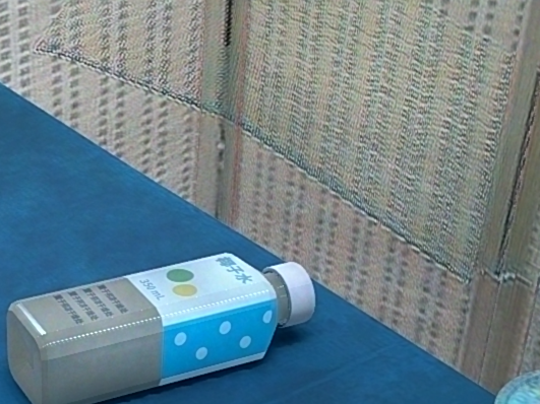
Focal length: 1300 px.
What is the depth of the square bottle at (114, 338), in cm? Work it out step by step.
True size: about 18.3 cm
Edge pixels: (9, 363), (288, 298)
Size in pixels = sqrt((288 - 9)^2 + (363 - 298)^2) = 286 px
Depth = focal length * true size / size in pixels = 1300 * 18.3 / 286 = 83.2 cm
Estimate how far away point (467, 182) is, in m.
1.135
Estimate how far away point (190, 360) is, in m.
0.798
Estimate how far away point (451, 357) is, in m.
1.204
